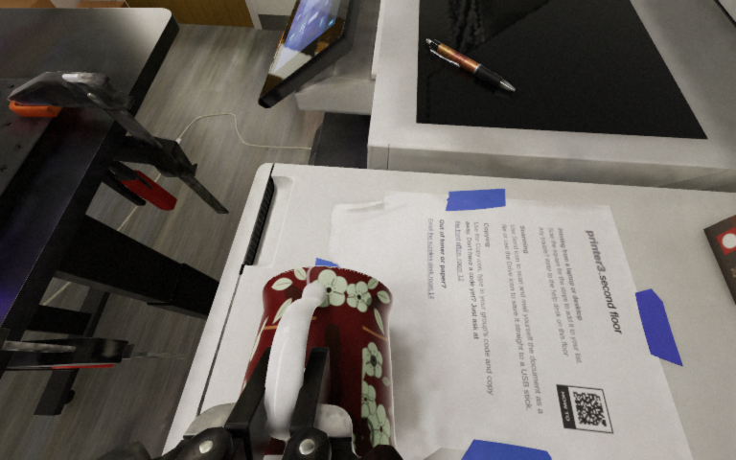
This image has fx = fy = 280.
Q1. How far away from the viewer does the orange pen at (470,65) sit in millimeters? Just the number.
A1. 345

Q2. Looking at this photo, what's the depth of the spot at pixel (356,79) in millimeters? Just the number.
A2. 394

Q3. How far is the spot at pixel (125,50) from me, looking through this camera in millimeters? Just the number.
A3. 323

